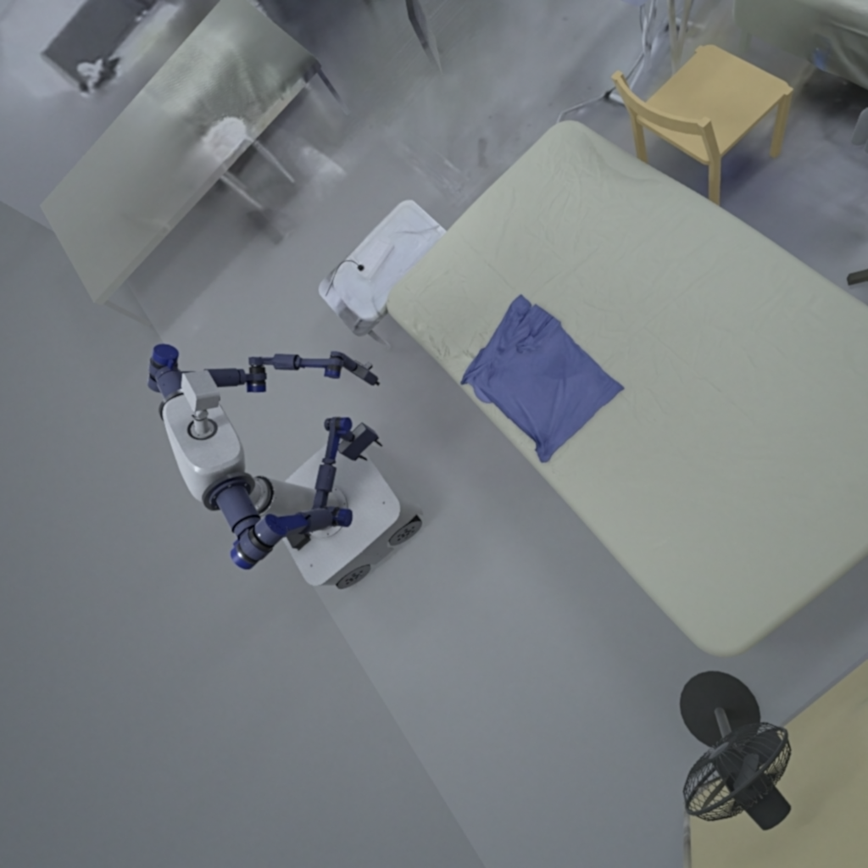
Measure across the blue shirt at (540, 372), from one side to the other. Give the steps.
True span ≈ 40.4 cm
Edge pixels: (502, 412), (573, 339)
Apparent span = √((573 − 502)² + (412 − 339)²) = 102 px
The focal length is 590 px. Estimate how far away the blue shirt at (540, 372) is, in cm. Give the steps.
Distance from the camera = focal length × true span ÷ apparent span = 590 × 40.4 ÷ 102 = 233.7 cm
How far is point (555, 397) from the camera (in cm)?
231.2
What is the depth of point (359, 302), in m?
2.98
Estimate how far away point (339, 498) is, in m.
2.75
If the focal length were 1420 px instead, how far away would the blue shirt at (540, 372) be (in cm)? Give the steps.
Distance from the camera = focal length × true span ÷ apparent span = 1420 × 40.4 ÷ 102 = 562.4 cm
